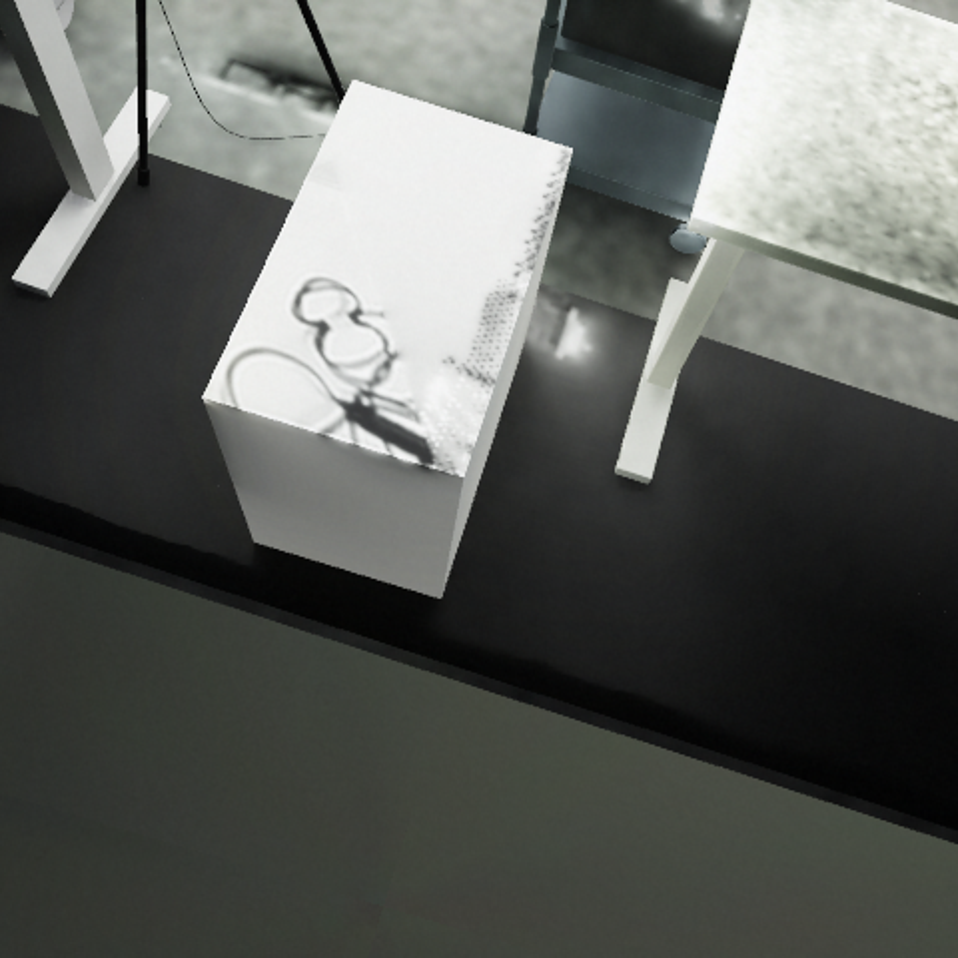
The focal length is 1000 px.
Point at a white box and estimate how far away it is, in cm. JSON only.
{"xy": [432, 316], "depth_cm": 136.9}
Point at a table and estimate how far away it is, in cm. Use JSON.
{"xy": [813, 140], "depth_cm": 133.5}
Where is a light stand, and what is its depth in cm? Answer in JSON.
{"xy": [140, 50], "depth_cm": 180.8}
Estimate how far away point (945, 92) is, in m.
1.413
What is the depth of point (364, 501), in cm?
145.6
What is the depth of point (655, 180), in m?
2.056
